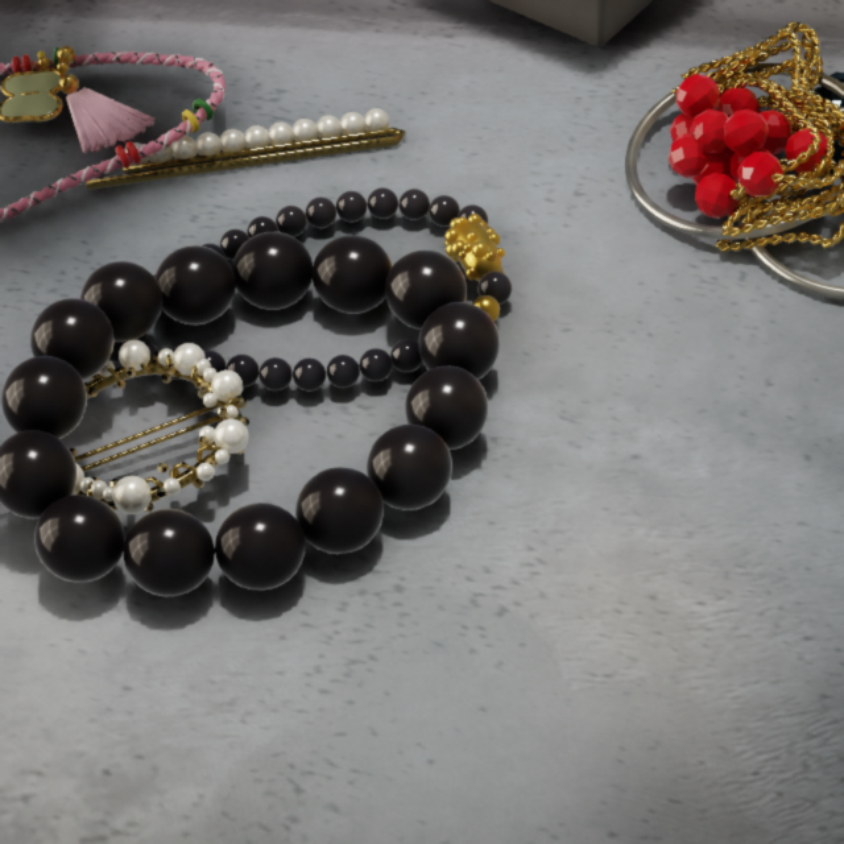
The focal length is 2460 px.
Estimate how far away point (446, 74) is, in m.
0.54
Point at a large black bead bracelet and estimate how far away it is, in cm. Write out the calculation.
Position in the image: (267, 558)
Edges: (4, 414), (487, 414)
Size in pixels = 487 - 4 = 483 px
Physical size ≈ 8.7 cm
Depth = focal length × physical size / size in pixels = 2460 × 8.7 / 483 = 44.3 cm
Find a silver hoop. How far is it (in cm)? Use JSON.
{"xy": [632, 150], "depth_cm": 51.0}
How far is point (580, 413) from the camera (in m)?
0.46
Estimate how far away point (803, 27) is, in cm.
51.3
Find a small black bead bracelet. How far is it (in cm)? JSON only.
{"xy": [462, 240], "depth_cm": 48.4}
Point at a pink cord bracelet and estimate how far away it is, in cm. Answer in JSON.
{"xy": [99, 110], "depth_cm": 52.0}
